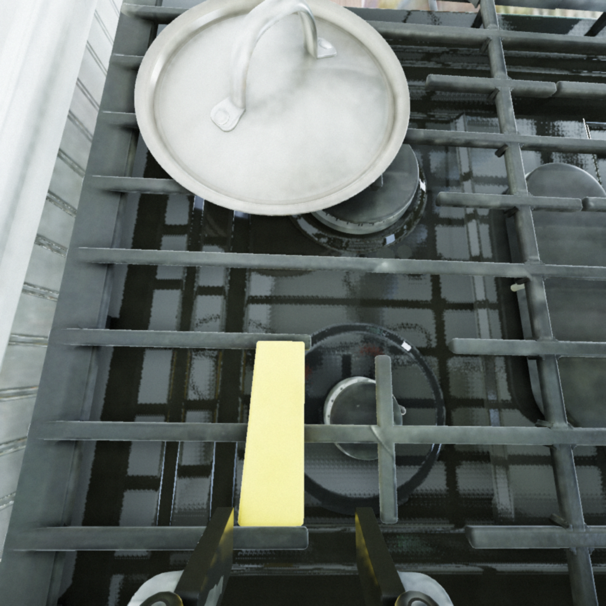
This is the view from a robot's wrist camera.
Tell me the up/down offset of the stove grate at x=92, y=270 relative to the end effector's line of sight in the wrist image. Up: 5 inches
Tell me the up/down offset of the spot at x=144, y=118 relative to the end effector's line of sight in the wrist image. Up: 9 inches
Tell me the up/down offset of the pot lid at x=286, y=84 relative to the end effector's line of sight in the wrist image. Up: 10 inches
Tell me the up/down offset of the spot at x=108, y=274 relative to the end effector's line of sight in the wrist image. Up: 5 inches
